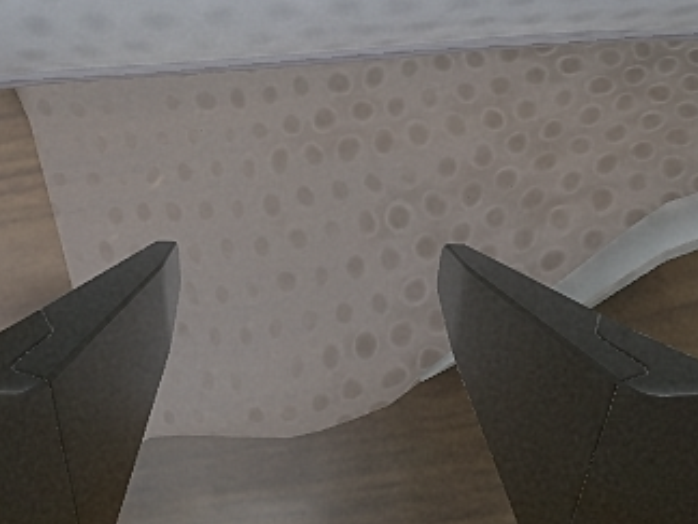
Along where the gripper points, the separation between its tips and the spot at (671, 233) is 2.8 cm.
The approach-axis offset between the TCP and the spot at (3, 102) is 6.3 cm.
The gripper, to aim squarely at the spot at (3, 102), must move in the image up.
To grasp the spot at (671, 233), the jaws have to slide right.
